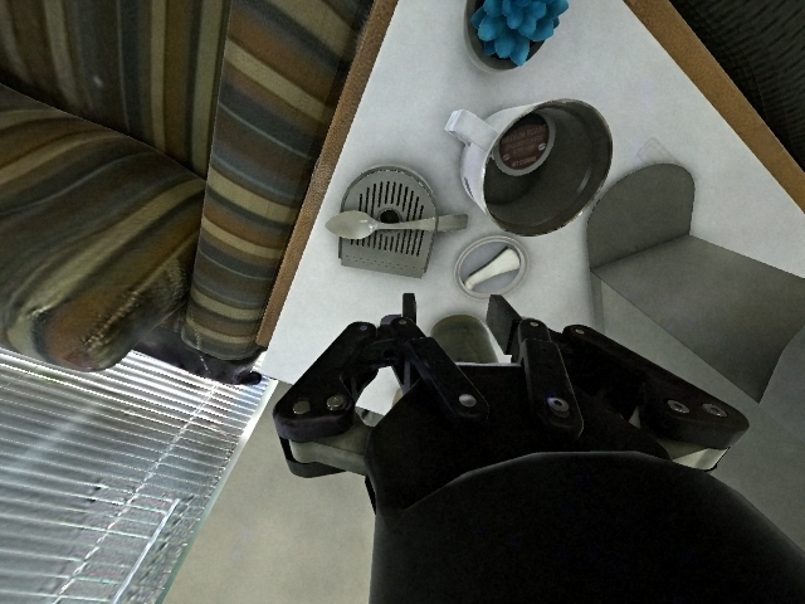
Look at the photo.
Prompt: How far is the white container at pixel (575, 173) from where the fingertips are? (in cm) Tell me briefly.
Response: 16.0 centimetres, roughly.

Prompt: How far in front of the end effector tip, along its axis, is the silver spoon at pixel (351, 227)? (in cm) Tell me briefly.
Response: It's 13.2 centimetres.

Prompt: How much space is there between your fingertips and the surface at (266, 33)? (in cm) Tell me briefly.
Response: approx 32.1 centimetres

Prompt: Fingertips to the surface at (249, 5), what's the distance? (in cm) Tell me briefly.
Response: 33.8 centimetres from the fingertips.

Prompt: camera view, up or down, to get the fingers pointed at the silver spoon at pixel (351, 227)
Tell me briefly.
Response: Camera frame says up.

